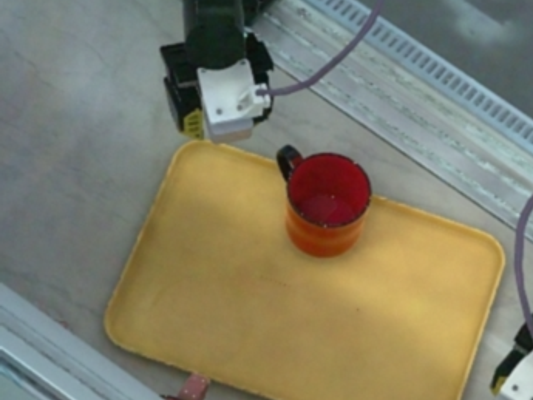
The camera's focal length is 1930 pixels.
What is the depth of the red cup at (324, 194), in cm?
209.7
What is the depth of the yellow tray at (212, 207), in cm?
206.5
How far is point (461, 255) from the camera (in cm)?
212.0
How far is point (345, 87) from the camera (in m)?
2.20
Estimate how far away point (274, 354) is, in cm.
203.2
